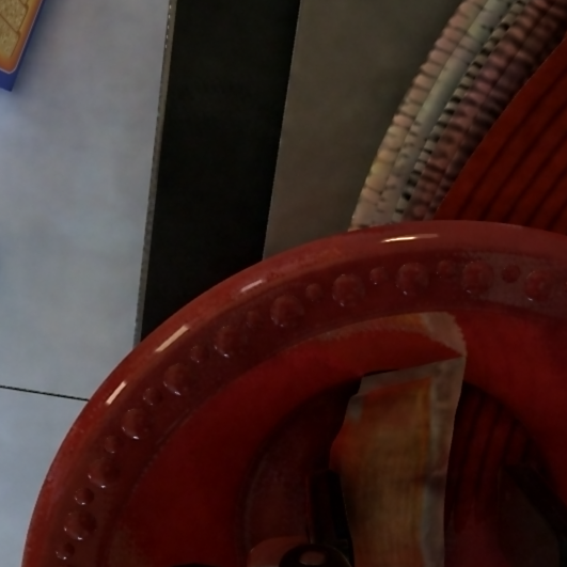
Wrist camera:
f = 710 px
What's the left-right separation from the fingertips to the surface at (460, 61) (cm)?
right 1.0

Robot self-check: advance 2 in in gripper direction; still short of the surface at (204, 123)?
No.

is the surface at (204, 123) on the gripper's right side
No.

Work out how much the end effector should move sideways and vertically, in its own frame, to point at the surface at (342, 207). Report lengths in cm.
left 1.6 / up 6.8

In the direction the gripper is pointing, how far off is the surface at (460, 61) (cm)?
1.8

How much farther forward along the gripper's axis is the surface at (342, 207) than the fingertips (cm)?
2.1

